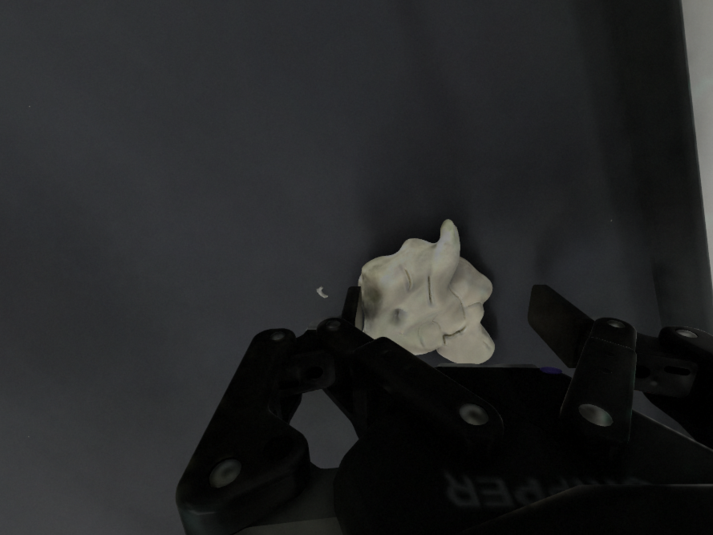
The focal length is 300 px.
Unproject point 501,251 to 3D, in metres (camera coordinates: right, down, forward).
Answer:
(0.083, -0.009, 0.164)

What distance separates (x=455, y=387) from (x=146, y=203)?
0.582 feet

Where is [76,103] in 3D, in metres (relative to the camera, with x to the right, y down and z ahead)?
(-0.134, -0.080, 0.154)

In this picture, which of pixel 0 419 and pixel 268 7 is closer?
pixel 268 7

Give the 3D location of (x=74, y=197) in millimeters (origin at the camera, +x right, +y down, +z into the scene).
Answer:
(-147, -38, 170)

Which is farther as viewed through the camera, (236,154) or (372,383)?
(236,154)

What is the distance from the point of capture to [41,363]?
0.680 ft

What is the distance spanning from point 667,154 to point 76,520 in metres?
0.452

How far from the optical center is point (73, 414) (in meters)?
0.220

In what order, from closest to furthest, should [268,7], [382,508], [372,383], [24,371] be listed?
[382,508]
[372,383]
[268,7]
[24,371]

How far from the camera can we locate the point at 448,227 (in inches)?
5.73

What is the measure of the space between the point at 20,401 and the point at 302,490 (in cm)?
26.3

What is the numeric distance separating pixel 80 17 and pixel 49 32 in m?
0.017

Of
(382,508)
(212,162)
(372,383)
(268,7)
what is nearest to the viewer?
(382,508)

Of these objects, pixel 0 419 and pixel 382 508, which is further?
pixel 0 419

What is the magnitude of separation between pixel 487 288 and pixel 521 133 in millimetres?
80

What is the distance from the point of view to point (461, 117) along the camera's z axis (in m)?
0.144

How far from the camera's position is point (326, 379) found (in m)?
0.109

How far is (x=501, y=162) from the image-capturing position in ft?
0.489

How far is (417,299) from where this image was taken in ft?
0.479

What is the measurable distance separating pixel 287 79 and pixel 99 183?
11.3 centimetres

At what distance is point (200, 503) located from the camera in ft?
0.183

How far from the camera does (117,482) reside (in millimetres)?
239
